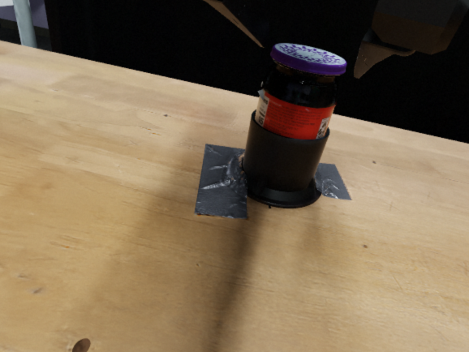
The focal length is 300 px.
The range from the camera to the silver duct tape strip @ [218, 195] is 29 cm.
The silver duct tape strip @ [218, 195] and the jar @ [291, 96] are 12 cm apart.
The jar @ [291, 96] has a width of 7 cm.
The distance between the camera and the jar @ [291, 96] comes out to 25 cm.
